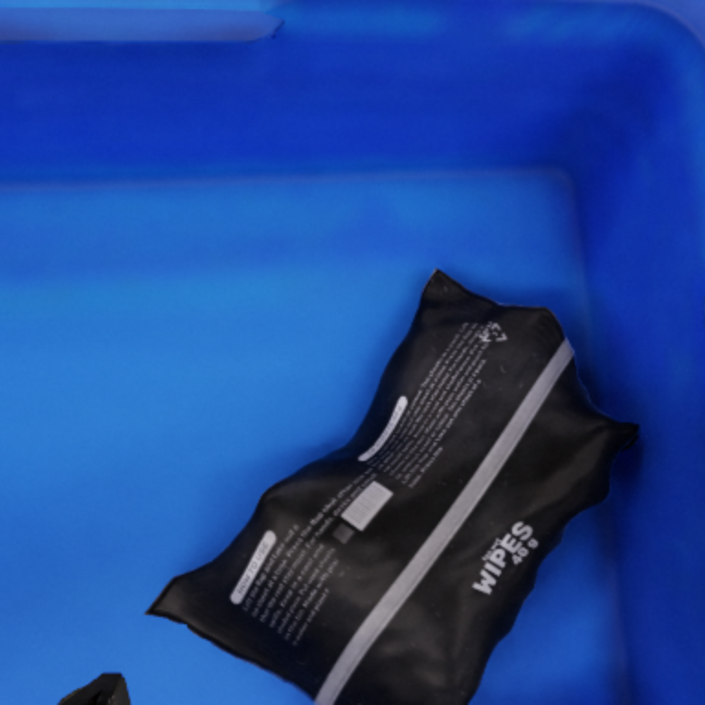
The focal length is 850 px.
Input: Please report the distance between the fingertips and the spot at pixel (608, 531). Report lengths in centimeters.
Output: Approximately 13.9 cm.
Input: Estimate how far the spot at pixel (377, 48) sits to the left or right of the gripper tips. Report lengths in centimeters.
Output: 1.7 cm left.
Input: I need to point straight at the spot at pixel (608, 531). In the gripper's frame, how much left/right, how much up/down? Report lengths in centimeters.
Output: 5.3 cm right and 6.6 cm down.
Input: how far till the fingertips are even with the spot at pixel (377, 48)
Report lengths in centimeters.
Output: Approximately 13.2 cm.
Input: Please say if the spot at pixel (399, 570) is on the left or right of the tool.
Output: Left.
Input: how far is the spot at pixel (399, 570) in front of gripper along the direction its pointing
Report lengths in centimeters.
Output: Approximately 7.5 cm.
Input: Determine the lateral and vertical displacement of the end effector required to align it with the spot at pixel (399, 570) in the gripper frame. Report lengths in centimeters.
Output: 1.2 cm left and 5.1 cm down.
